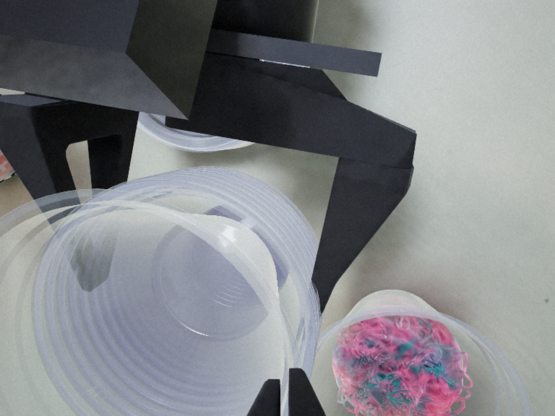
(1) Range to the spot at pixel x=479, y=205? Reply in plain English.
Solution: About 25.5 centimetres from the camera.
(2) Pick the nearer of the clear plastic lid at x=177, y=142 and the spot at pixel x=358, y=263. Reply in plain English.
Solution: That would be the clear plastic lid at x=177, y=142.
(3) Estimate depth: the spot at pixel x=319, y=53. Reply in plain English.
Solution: Somewhere near 12.0 centimetres.
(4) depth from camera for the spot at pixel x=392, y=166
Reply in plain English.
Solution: The depth is 12.4 centimetres.
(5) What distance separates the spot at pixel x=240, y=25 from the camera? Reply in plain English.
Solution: The camera is 12.9 centimetres from the spot at pixel x=240, y=25.
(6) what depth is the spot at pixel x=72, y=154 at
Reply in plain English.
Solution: I'd estimate 29.7 centimetres.
